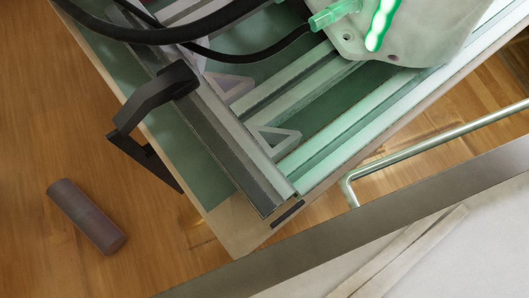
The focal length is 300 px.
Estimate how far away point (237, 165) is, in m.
0.268
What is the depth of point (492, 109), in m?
1.187
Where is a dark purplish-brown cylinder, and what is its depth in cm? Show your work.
Pixel: (73, 195)
Endpoints: (53, 182), (118, 248)
Apparent size = √((118 − 53)² + (248 − 182)²) = 93 px
True size ≈ 29.4 cm
Depth = focal length × true size ÷ apparent size = 300 × 29.4 ÷ 93 = 94.8 cm
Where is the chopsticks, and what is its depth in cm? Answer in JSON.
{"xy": [381, 286], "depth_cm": 30.4}
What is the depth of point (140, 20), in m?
0.313
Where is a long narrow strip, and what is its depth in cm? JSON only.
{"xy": [351, 284], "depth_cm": 30.5}
